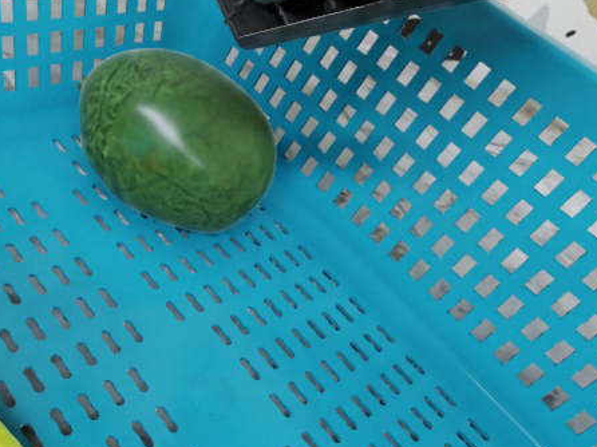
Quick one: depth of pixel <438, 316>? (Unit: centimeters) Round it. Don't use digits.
twenty-five centimetres
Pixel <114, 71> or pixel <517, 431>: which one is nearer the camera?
pixel <114, 71>
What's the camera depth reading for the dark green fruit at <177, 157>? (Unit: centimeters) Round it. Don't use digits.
twenty centimetres
